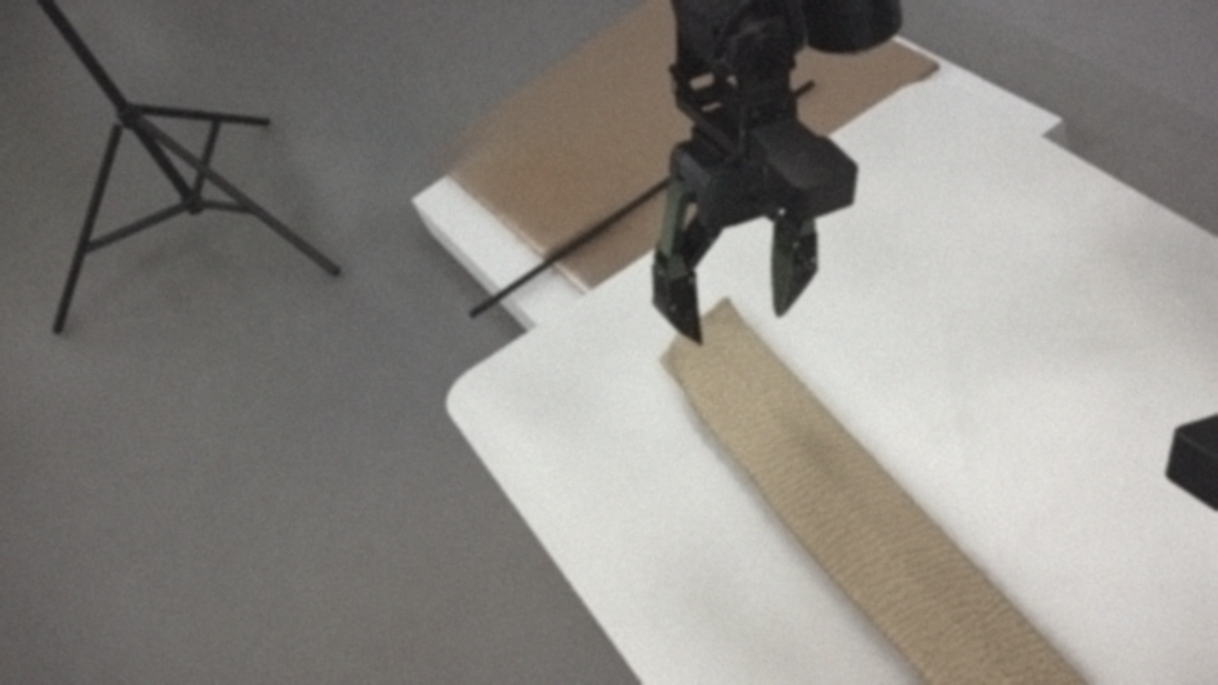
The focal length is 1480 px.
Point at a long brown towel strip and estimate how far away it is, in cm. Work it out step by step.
Pixel: (777, 421)
Edge pixels: (820, 566), (903, 489)
Apparent span = √((903 - 820)² + (566 - 489)²) = 113 px
True span ≈ 9.0 cm
Depth = focal length · true span / apparent span = 1480 · 9.0 / 113 = 117.9 cm
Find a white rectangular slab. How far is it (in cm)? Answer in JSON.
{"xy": [488, 261], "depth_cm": 267.5}
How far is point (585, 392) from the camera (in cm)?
133.3
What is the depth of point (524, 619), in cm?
221.0
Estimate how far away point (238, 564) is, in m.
2.510
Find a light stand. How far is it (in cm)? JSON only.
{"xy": [250, 204], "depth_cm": 296.3}
